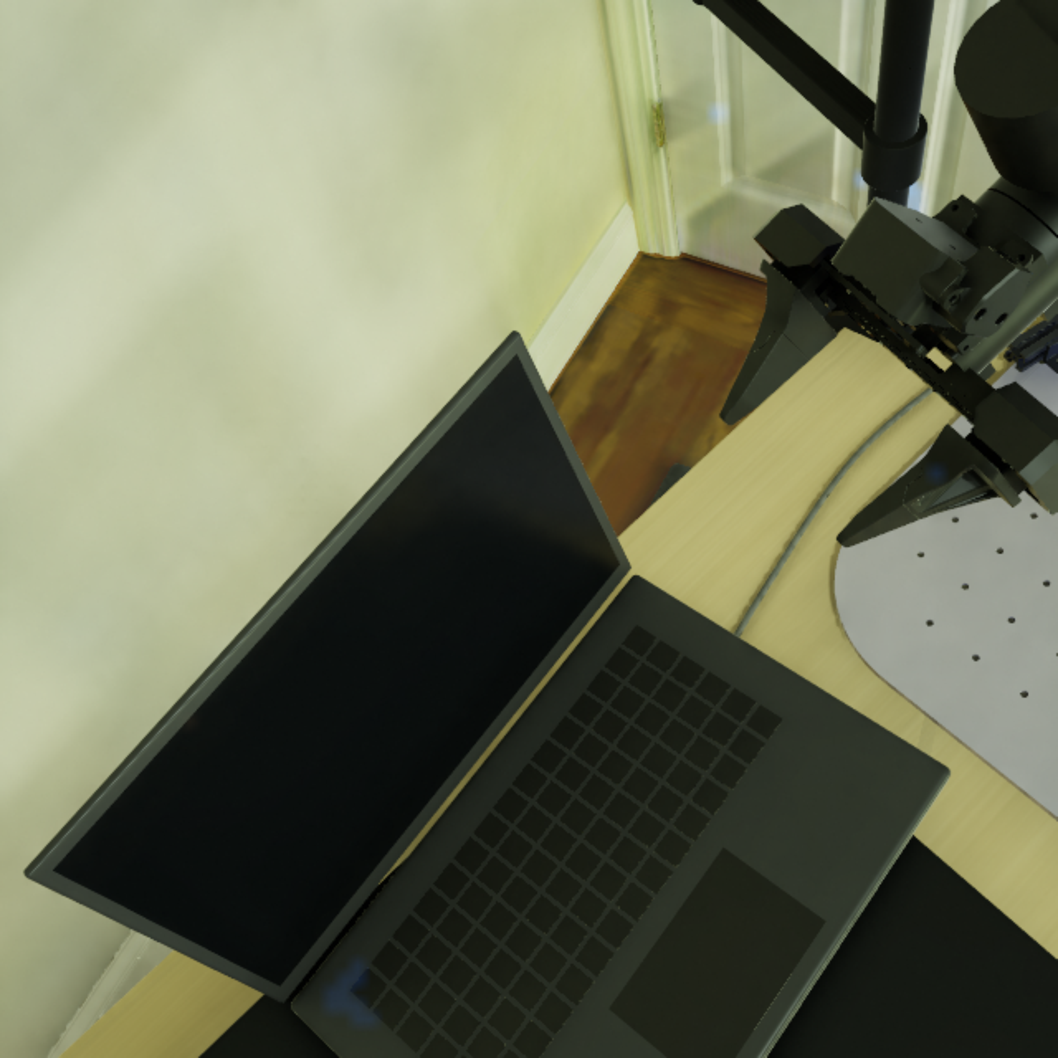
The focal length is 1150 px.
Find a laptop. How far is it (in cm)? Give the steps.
Location: (627, 837)
Endpoints: (472, 775), (786, 1025)
Span in pixels = √((786 − 472)² + (1025 − 775)²) = 401 px
Actual span ≈ 22.8 cm
Distance = focal length × actual span / span in pixels = 1150 × 22.8 / 401 = 65.4 cm
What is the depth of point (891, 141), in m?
0.780
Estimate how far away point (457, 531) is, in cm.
61.1
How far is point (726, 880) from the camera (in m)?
0.657
